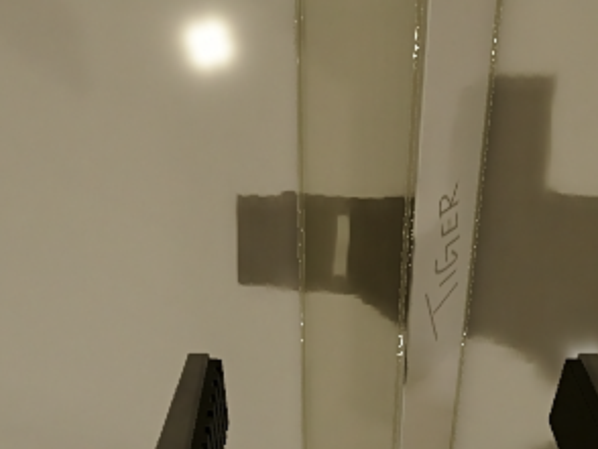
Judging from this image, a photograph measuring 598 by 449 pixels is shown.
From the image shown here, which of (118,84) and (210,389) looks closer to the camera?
(210,389)

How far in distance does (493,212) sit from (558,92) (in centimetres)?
4.3

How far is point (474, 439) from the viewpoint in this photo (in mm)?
261

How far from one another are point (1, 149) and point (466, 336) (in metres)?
0.175

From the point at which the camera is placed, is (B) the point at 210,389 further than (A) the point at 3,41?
No

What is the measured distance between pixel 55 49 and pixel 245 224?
0.080m

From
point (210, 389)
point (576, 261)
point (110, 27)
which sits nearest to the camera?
point (210, 389)

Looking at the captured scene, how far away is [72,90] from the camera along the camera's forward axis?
217mm

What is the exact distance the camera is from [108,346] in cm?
25.0

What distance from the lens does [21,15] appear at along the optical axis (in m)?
0.209

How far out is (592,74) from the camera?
8.26 inches

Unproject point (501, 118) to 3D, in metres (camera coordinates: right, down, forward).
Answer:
(0.065, -0.034, 0.216)

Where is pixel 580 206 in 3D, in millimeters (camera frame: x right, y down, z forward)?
(96, -6, 225)

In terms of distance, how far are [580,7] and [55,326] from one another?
0.209 m

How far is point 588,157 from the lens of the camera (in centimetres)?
21.9

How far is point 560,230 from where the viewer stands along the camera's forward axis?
0.749 ft

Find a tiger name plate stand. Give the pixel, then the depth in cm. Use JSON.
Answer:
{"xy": [409, 86], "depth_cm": 16.6}

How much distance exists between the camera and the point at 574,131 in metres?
0.216
